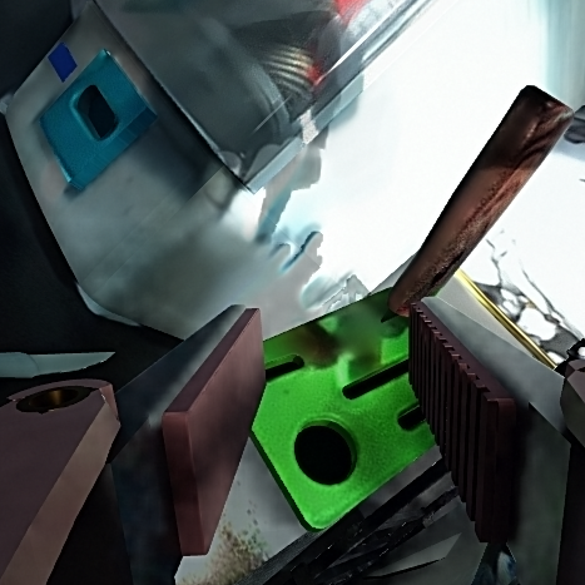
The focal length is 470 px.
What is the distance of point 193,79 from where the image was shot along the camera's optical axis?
45.0cm

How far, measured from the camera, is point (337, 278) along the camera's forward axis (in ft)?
1.996

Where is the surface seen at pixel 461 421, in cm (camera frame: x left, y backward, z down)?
(-2.3, -6.1, 1.8)

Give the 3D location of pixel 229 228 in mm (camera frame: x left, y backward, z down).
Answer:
(58, -456, -59)

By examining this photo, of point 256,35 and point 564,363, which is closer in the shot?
point 564,363

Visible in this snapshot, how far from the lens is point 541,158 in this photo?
0.559 feet

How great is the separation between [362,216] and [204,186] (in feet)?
0.658

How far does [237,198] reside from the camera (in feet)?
1.425

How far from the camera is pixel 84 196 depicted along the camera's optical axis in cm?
48.1

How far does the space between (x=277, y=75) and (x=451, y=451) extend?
0.397 metres

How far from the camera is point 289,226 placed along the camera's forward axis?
49.6 centimetres

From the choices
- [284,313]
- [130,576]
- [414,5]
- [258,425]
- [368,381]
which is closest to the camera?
[130,576]

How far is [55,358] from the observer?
33.8 cm

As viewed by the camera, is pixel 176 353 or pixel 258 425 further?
pixel 258 425

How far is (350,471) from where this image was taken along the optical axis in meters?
0.173

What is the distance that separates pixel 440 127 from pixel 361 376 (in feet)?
1.314

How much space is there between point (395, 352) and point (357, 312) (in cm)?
2.6

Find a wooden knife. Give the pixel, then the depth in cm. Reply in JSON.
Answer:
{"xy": [505, 173], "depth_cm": 17.1}
